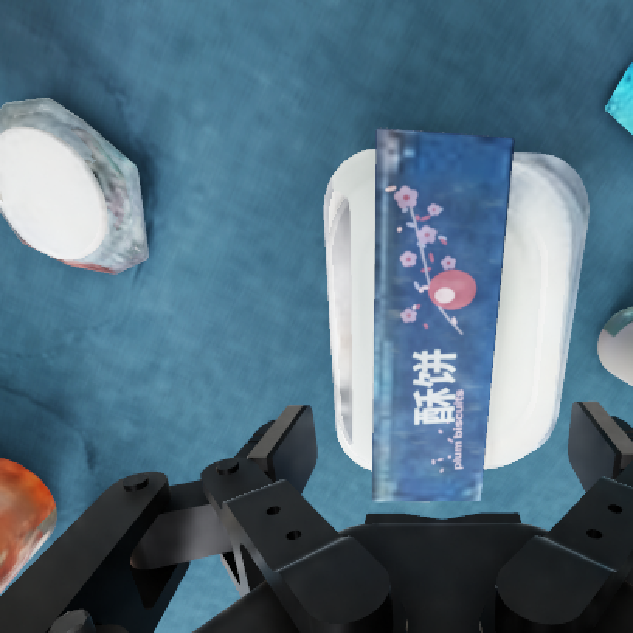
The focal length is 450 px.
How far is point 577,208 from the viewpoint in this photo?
0.217 metres

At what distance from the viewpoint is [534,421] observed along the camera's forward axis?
0.227 meters

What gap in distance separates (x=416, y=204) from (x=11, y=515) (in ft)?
1.127

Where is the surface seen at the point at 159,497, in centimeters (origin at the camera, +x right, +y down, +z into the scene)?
(-3.2, 4.1, 10.3)

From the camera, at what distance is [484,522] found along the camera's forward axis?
0.076 metres

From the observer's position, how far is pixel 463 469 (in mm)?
212

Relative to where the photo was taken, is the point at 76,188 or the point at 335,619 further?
the point at 76,188

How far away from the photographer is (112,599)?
0.083m

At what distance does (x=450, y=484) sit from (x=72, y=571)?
179 mm

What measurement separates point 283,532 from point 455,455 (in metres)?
0.162

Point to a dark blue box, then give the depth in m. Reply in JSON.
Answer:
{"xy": [432, 280], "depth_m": 0.202}

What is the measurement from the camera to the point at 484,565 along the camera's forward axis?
6.4cm

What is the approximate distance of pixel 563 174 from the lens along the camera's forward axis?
0.717ft

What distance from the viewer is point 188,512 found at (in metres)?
0.104

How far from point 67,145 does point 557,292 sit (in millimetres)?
272

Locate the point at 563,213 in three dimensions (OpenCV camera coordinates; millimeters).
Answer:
(127, -52, 214)

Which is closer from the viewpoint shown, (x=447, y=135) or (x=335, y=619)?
(x=335, y=619)

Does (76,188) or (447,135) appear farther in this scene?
(76,188)
